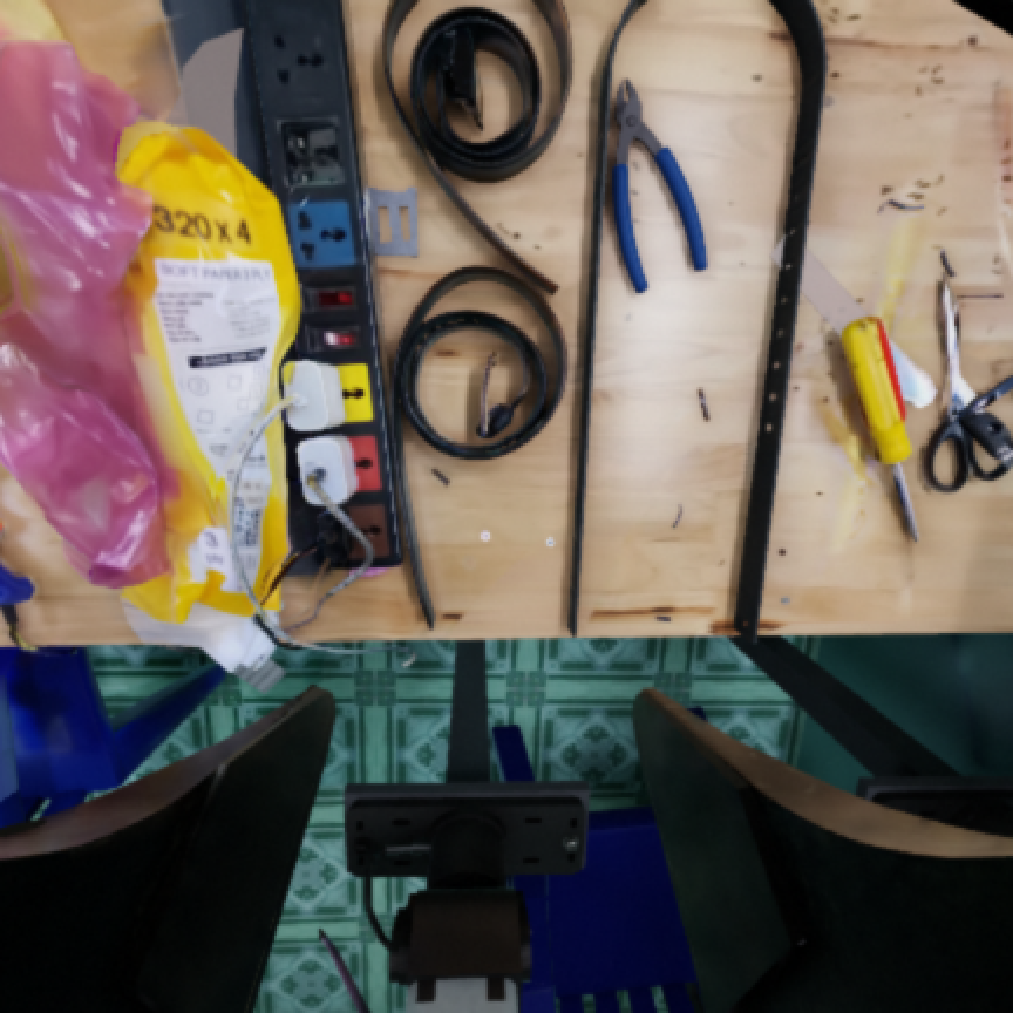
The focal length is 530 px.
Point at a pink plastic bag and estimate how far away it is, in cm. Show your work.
Position in the image: (78, 357)
Edges: (41, 40), (75, 572)
Size in pixels = √((75 - 41)² + (572 - 40)²) = 533 px
True size ≈ 27.8 cm
Distance = focal length · true size / size in pixels = 530 · 27.8 / 533 = 27.6 cm
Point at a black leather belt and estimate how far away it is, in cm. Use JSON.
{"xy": [760, 512], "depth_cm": 40.3}
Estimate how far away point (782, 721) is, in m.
1.092
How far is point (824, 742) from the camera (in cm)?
103.5
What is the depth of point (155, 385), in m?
0.284
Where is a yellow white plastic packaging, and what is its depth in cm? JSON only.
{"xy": [200, 366], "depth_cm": 26.5}
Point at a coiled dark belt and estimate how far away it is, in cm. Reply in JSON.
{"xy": [500, 155], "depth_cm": 33.9}
